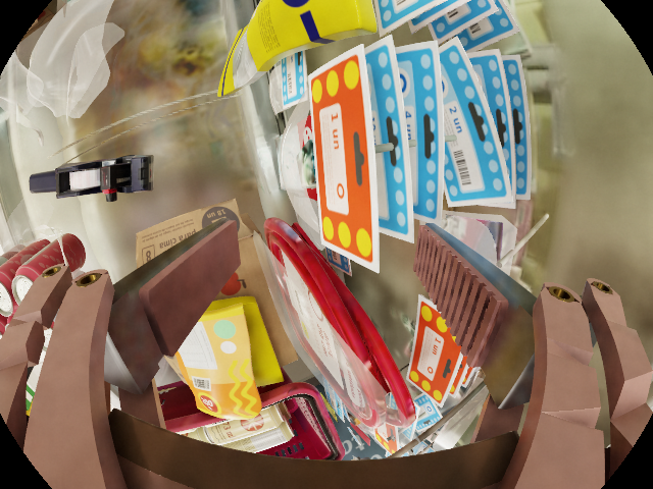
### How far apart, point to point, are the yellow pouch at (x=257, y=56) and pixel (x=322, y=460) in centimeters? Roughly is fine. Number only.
20

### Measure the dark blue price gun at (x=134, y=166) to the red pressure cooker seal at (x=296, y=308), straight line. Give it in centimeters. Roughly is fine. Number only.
26

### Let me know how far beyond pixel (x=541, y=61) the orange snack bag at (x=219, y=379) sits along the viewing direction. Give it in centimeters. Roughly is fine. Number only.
15

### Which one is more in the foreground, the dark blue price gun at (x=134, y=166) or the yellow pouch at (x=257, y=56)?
yellow pouch

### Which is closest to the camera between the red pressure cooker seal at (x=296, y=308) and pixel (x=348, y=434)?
red pressure cooker seal at (x=296, y=308)

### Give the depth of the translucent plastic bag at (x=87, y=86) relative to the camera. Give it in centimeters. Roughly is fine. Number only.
14

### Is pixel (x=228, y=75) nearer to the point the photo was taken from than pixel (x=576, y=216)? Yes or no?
no

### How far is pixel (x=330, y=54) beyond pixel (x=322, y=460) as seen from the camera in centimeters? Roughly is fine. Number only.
33

